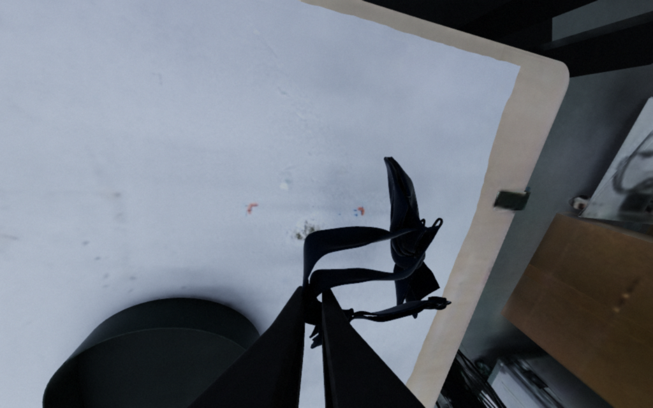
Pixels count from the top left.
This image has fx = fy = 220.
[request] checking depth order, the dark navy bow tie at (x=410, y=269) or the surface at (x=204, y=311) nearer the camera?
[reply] dark navy bow tie at (x=410, y=269)
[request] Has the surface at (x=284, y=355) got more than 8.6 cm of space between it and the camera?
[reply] no
